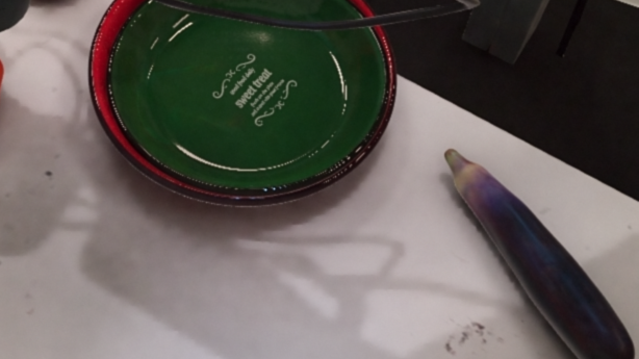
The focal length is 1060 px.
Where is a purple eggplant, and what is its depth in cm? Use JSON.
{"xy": [614, 350], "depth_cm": 73.7}
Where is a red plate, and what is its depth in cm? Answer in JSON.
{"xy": [113, 26], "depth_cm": 86.4}
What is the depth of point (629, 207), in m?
0.841
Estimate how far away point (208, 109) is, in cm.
85.6
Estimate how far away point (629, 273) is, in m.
0.814
